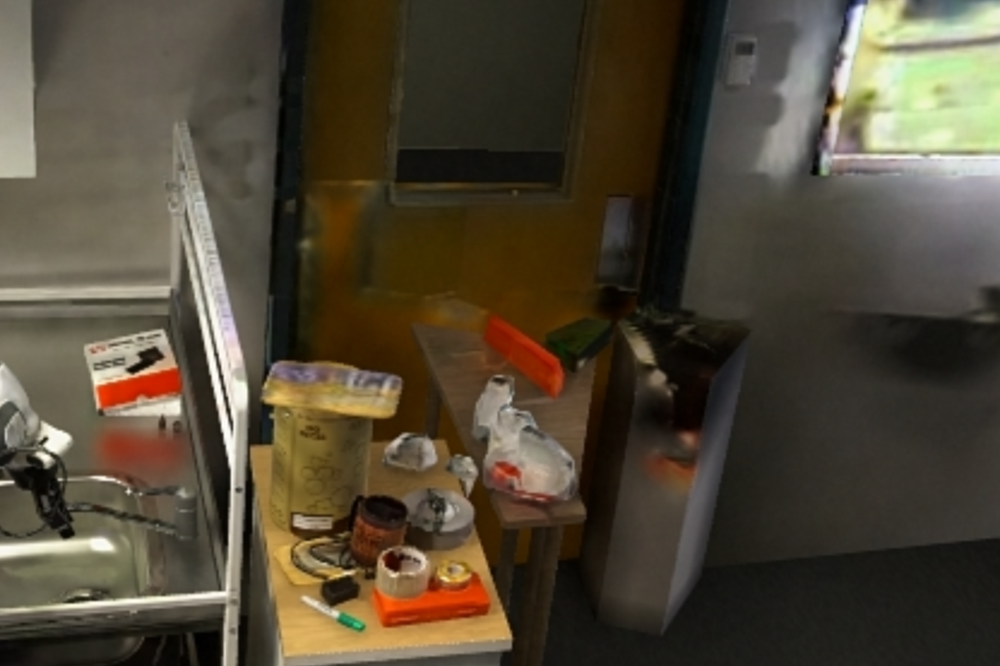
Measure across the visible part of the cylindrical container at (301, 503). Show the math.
Actual size ~ 17.3 cm
Edges: (272, 472), (367, 472)
Apparent size = 367 - 272 = 95 px
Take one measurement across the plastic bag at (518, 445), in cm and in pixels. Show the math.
Actual size ~ 14.6 cm
Edges: (483, 472), (540, 430)
Apparent size = sqrt((540 - 483)**2 + (472 - 430)**2) = 71 px
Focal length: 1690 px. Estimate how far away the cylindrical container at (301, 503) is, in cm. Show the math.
Distance from the camera = focal length * actual size / apparent size = 1690 * 17.3 / 95 = 307.8 cm
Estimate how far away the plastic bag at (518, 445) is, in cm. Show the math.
Distance from the camera = focal length * actual size / apparent size = 1690 * 14.6 / 71 = 347.5 cm
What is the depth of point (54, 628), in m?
2.82
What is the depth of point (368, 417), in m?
3.02
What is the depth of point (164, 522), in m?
3.06
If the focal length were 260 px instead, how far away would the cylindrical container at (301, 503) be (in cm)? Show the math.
Distance from the camera = focal length * actual size / apparent size = 260 * 17.3 / 95 = 47.3 cm
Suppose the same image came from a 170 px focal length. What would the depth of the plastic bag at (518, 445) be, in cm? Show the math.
Distance from the camera = focal length * actual size / apparent size = 170 * 14.6 / 71 = 35.0 cm
